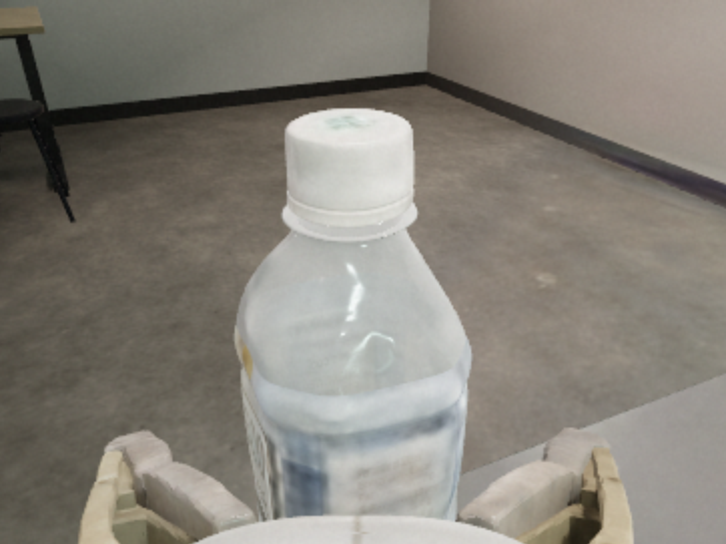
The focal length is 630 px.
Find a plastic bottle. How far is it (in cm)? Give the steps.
Position in the image: (396, 430)
Endpoints: (241, 362), (471, 362)
Size in the image = 471 - 241 = 230 px
Real size: about 6.0 cm
Depth = focal length * real size / size in the image = 630 * 6.0 / 230 = 16.4 cm
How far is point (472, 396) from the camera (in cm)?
172.3
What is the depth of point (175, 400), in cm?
171.2
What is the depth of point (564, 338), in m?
1.96
